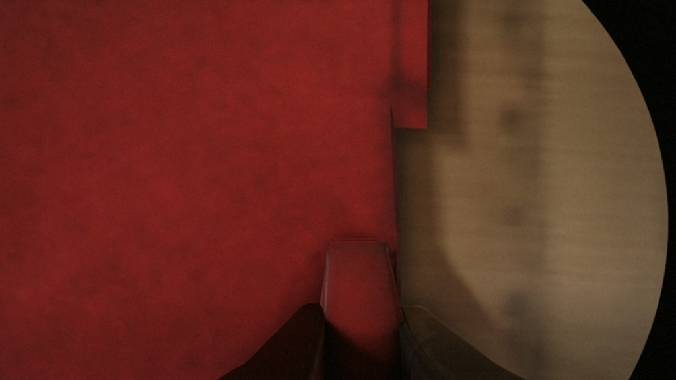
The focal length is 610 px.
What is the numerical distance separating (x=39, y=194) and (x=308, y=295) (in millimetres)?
51

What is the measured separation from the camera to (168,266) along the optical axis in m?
0.108

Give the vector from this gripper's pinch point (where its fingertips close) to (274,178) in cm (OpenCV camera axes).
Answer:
(-1.5, -2.7, 0.0)

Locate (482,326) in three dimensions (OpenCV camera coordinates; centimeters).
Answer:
(2.8, 2.7, 12.0)

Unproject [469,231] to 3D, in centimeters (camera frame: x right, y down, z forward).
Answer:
(2.6, 0.8, 12.0)

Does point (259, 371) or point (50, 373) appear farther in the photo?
point (50, 373)

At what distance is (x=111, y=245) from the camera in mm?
109

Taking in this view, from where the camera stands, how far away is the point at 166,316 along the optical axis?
109 mm

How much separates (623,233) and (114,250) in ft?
0.316

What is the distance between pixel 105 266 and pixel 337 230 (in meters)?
0.042

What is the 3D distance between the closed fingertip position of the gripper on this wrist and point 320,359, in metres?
0.023

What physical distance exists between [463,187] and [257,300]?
0.149 ft

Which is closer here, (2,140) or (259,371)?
(259,371)

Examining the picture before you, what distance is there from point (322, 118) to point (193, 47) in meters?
0.026

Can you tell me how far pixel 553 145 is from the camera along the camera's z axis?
0.121m

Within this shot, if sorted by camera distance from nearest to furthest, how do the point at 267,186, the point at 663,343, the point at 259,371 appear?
the point at 663,343, the point at 259,371, the point at 267,186

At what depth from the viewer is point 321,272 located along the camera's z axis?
0.106 meters

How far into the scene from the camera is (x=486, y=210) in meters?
0.120

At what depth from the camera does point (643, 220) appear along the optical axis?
4.74 inches

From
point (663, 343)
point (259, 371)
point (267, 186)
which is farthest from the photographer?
point (267, 186)

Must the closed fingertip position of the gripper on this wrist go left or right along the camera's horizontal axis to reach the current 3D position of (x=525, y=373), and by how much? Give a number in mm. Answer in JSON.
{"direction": "right", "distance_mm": 33}

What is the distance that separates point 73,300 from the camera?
0.358ft

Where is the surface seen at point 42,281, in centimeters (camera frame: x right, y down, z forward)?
(-5.3, 1.6, 10.9)

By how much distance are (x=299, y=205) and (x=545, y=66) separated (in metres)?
0.057

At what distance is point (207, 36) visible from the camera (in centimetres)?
10.8
